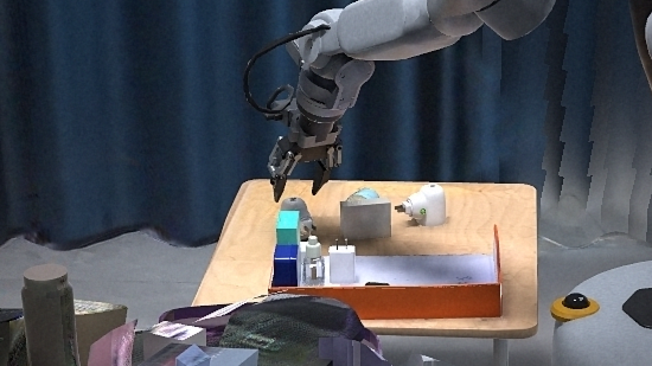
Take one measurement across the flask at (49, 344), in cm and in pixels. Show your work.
Physical size ≈ 5.2 cm
Endpoints: (27, 347), (76, 341)
Size in the image = √((76 - 27)² + (347 - 341)²) = 49 px
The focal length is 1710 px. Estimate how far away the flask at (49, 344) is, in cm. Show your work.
Distance from the camera = focal length × physical size / size in the image = 1710 × 5.2 / 49 = 181.5 cm
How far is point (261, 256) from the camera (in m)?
2.446
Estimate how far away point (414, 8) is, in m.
2.080
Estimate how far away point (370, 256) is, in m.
2.432
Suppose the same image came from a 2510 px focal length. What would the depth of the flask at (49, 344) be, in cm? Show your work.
Distance from the camera = focal length × physical size / size in the image = 2510 × 5.2 / 49 = 266.4 cm
